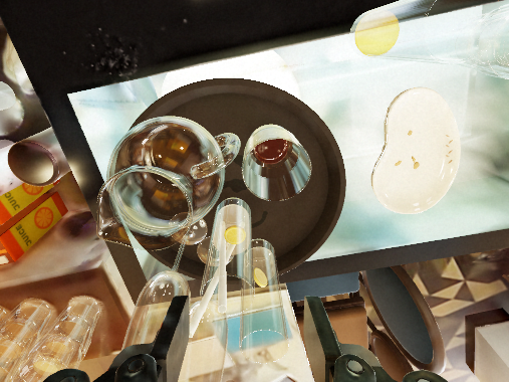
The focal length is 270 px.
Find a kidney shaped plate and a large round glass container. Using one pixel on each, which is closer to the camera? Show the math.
Kidney shaped plate: pixel (433, 148), depth ≈ 40.7 cm
Large round glass container: pixel (159, 173), depth ≈ 25.6 cm
Comparison: 25.6 < 40.7
Closer to the camera: large round glass container
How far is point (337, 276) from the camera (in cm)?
146.7
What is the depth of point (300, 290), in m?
1.495
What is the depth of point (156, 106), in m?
0.376
